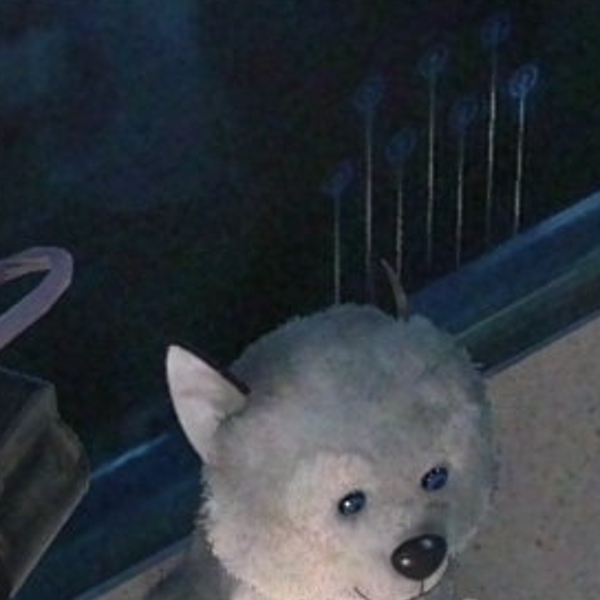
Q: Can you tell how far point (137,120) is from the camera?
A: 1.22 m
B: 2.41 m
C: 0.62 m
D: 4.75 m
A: A
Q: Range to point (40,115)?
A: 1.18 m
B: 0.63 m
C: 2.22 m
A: A
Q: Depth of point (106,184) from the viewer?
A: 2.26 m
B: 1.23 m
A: B
